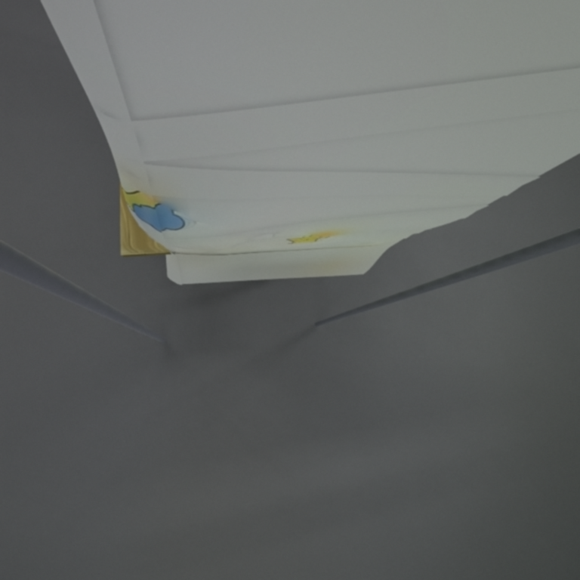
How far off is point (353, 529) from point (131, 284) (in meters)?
1.409

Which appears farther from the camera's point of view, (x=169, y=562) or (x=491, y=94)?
(x=169, y=562)

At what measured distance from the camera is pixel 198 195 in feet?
1.362

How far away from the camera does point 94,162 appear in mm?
1443

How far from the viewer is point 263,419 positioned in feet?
4.565

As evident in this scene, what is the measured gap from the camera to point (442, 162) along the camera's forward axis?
0.429m

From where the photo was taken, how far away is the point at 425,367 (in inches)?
64.35

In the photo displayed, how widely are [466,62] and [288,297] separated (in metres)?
1.291

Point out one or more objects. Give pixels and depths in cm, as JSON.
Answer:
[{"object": "white panel", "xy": [109, 92], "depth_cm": 26.3}]

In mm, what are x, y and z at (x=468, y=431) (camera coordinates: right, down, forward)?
(891, 706, 1618)

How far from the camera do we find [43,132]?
55.76 inches

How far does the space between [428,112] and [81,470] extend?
1515mm

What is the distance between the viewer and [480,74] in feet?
0.944

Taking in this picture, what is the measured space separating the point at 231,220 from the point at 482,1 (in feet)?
1.185

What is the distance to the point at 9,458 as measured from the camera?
3.781 ft

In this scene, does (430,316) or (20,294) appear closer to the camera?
(20,294)

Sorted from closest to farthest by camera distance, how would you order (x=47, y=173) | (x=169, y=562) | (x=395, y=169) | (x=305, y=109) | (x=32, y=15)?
1. (x=305, y=109)
2. (x=395, y=169)
3. (x=169, y=562)
4. (x=47, y=173)
5. (x=32, y=15)

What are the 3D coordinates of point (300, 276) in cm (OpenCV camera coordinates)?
(3.1, -4.1, 100.1)
